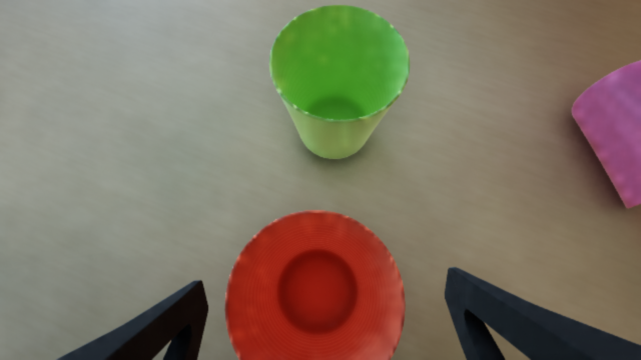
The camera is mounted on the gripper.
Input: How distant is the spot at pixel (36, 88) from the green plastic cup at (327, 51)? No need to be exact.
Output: approx. 26 cm
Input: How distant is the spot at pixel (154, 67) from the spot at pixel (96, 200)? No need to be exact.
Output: approx. 12 cm
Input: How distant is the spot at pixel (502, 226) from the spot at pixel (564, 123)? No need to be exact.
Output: approx. 11 cm
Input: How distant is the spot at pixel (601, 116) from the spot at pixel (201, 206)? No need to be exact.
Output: approx. 29 cm
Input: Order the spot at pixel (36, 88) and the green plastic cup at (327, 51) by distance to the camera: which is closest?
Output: the green plastic cup at (327, 51)
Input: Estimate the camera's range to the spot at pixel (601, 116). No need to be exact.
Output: approx. 21 cm
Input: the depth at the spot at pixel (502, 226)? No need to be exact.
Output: approx. 23 cm
